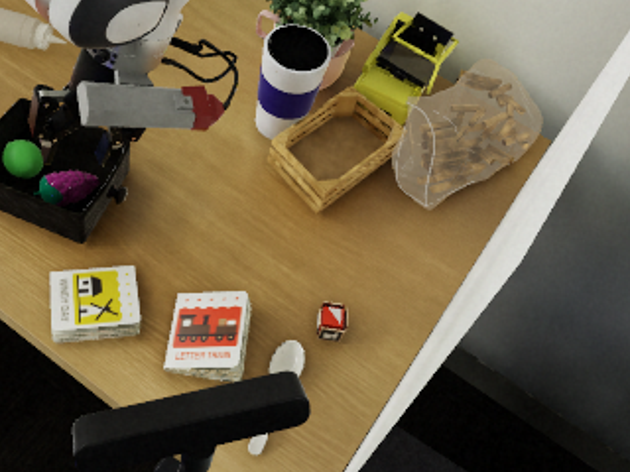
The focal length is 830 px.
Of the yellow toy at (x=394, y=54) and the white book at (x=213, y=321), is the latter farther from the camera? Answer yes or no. no
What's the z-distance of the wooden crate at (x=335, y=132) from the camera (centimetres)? 122.8 cm
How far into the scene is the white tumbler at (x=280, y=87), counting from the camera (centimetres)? 109.6 cm
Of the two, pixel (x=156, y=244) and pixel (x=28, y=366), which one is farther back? pixel (x=28, y=366)
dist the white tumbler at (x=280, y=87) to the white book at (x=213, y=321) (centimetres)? 32.4 cm
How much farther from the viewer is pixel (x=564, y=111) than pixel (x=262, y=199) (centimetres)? 17.6 cm
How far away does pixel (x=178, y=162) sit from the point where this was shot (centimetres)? 114.8 cm
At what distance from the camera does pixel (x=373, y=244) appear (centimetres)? 114.1 cm
